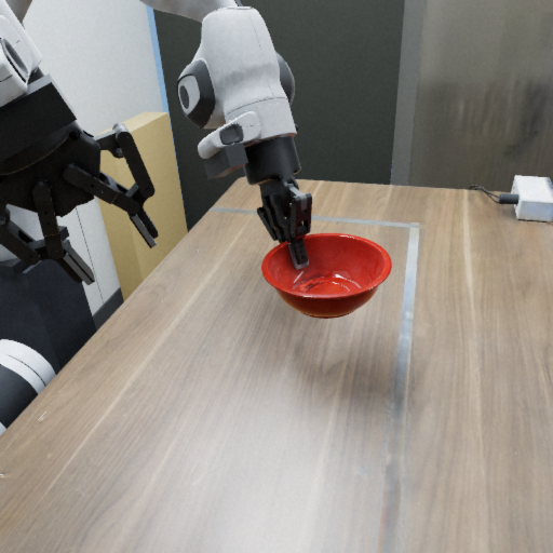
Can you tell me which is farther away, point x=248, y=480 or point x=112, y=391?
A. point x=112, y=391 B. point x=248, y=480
A. point x=112, y=391
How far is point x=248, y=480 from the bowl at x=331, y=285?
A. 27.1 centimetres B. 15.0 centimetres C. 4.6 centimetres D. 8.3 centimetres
A. 27.1 centimetres
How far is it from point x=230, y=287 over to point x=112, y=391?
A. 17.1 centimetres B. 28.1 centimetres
B. 28.1 centimetres
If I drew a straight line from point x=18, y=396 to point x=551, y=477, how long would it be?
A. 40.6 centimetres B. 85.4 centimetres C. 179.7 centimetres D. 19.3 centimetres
B. 85.4 centimetres
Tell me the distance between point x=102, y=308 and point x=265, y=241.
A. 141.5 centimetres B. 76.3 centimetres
A. 141.5 centimetres
